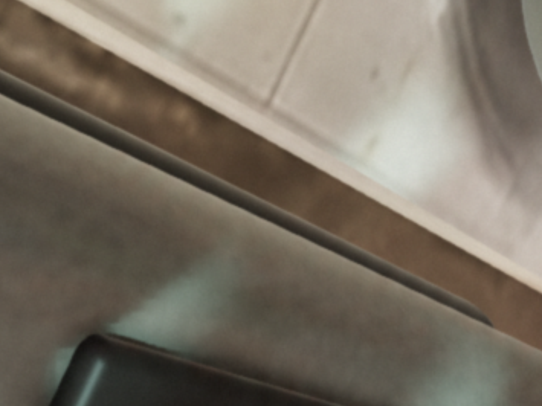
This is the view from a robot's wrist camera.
<question>Tell me the distance from the camera to the spot at pixel 385,263. No need to be exact. Don't use digits.</question>
<answer>forty-eight centimetres</answer>
<question>please estimate depth for the spot at pixel 95,389
No need to be exact. Don't use digits.</question>
<answer>twenty-four centimetres</answer>
<question>distance from camera to the spot at pixel 124,205? No need to be exact. Don't use digits.</question>
<answer>twenty-six centimetres</answer>
<question>Which is closest to the camera between the spot at pixel 22,289 and the spot at pixel 170,234?</question>
<answer>the spot at pixel 22,289</answer>
